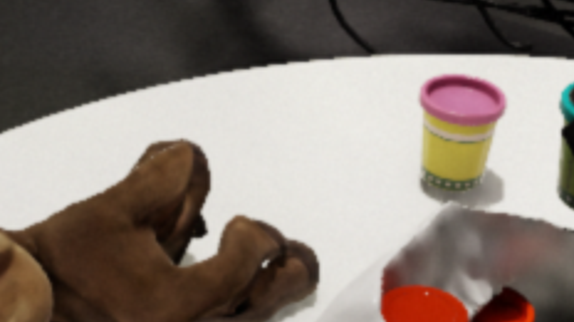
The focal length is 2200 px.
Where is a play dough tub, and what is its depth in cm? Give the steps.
Pixel: (454, 159)
Opposite edges: (421, 147), (486, 158)
Size in pixels = sqrt((486 - 421)^2 + (158 - 147)^2) = 66 px
Physical size ≈ 3.9 cm
Distance = focal length * physical size / size in pixels = 2200 * 3.9 / 66 = 130.0 cm
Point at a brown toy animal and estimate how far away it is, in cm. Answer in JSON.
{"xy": [139, 273], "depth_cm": 110.2}
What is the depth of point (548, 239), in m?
1.10
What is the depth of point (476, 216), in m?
1.07
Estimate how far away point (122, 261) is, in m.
1.10
